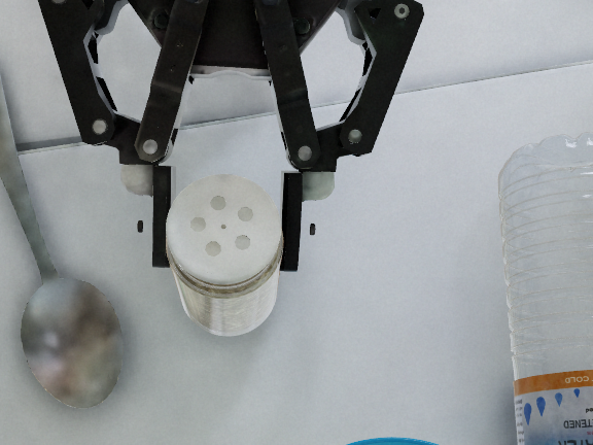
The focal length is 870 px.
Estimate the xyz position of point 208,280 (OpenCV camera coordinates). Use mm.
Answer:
(-29, 19, 290)

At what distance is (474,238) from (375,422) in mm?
98

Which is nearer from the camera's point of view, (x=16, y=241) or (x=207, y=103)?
(x=16, y=241)

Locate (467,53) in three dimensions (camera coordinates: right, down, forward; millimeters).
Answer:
(88, -87, 450)

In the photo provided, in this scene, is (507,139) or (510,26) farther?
(510,26)

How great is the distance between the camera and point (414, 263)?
40.4 centimetres

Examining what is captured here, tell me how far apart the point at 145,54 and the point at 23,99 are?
6.4 centimetres

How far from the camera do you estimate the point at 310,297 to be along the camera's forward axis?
1.302 feet

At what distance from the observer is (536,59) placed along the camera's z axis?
45.1cm

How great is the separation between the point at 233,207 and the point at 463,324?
0.485ft

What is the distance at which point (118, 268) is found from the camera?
396 mm

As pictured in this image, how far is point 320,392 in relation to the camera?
0.385m

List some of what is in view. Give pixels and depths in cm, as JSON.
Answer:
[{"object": "clear plastic bottle", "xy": [565, 387], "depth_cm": 33.5}, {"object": "silver spoon", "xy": [79, 376], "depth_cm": 37.1}]

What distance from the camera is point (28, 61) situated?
17.18 inches

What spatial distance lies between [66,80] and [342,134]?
0.100 metres

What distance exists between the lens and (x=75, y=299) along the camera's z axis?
1.273 feet

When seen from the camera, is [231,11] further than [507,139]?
No

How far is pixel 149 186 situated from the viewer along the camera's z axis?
1.047 feet
